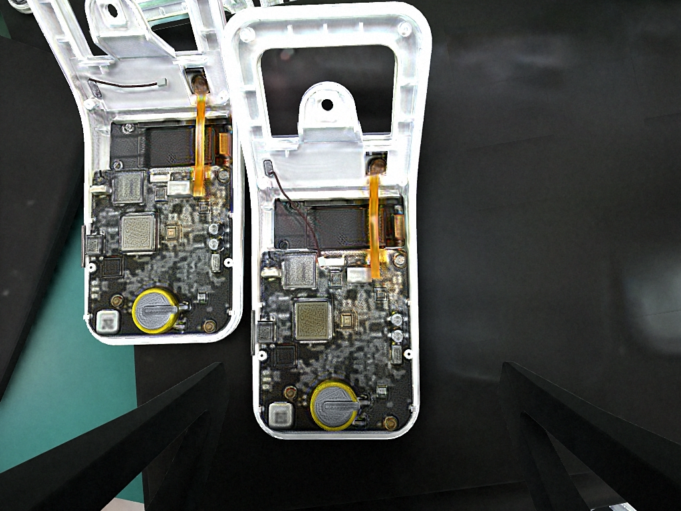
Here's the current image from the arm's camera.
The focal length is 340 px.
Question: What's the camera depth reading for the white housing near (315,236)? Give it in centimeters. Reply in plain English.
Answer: Somewhere near 15.4 centimeters.

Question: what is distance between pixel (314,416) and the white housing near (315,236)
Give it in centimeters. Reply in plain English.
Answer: ~7.7 centimeters

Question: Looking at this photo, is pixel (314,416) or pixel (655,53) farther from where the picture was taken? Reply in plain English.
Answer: It's pixel (655,53).

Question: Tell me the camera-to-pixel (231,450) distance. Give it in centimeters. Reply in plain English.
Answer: Close to 16.0 centimeters.

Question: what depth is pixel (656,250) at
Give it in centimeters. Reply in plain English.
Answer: I'd estimate 16.3 centimeters.

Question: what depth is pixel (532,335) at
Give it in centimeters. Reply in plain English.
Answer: Around 16.1 centimeters.

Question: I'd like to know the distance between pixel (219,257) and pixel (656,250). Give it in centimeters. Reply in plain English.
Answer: 20.6 centimeters or so.

